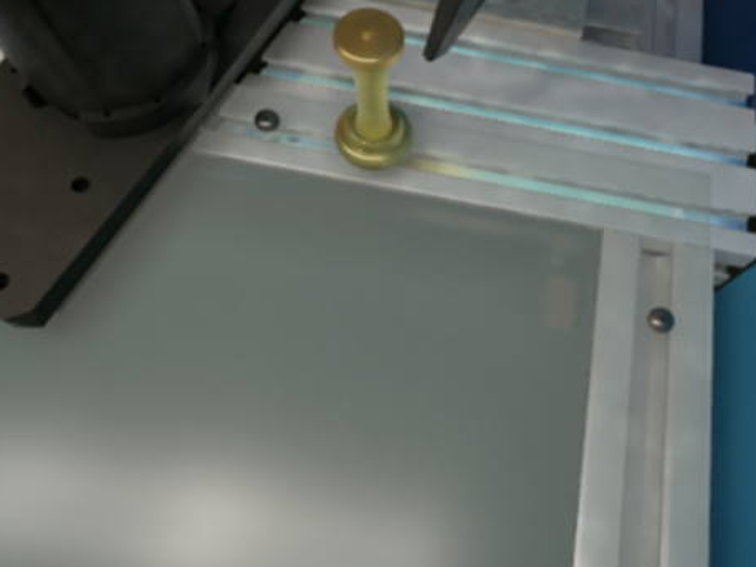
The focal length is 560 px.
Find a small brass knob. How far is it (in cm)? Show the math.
Pixel: (368, 33)
Opposite edges: (371, 8), (374, 170)
Size in pixels = √((374 - 371)² + (170 - 8)²) = 162 px
Physical size ≈ 5.2 cm
Distance = focal length · physical size / size in pixels = 560 · 5.2 / 162 = 18.0 cm
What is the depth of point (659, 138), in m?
0.234
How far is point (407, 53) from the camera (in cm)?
23.2
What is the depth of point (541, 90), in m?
0.231
